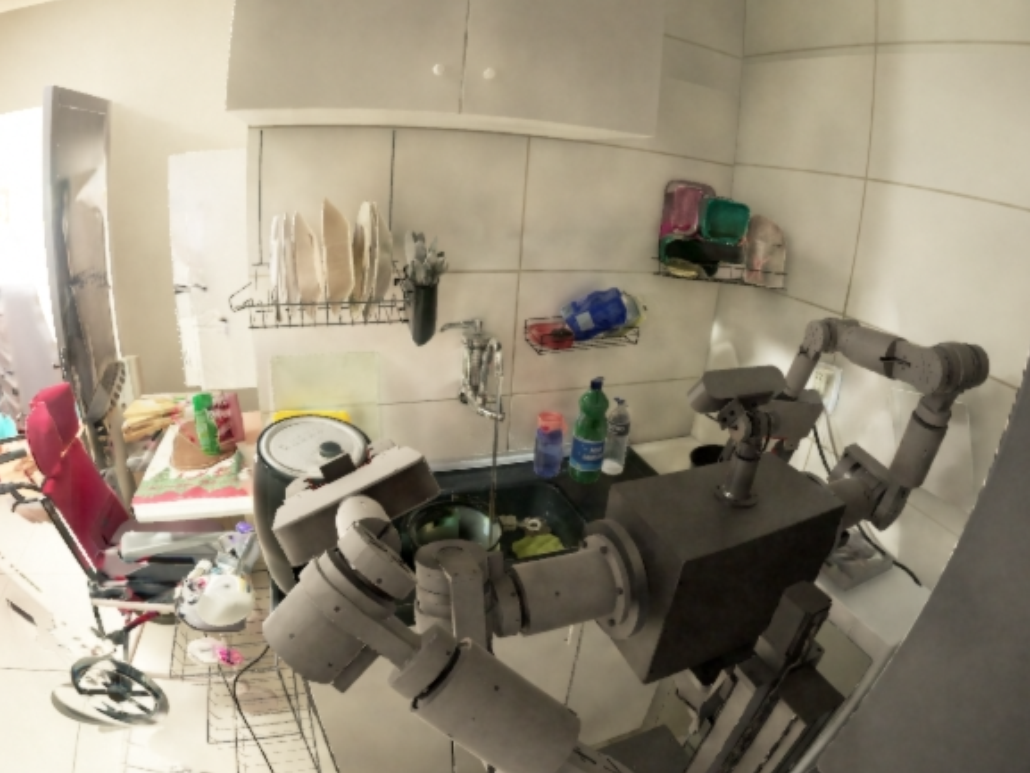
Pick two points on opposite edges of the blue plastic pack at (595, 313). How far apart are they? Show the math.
Actual size ~ 14.8 cm
Endpoints: (568, 326), (622, 301)
Size in pixels = sqrt((622 - 568)**2 + (326 - 301)**2) = 60 px
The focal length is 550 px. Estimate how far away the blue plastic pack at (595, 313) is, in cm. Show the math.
Distance from the camera = focal length * actual size / size in pixels = 550 * 14.8 / 60 = 135.7 cm
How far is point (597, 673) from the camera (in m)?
1.33
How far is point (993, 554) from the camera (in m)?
0.29
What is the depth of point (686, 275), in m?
1.37
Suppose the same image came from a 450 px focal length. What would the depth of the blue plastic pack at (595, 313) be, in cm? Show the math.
Distance from the camera = focal length * actual size / size in pixels = 450 * 14.8 / 60 = 111.0 cm
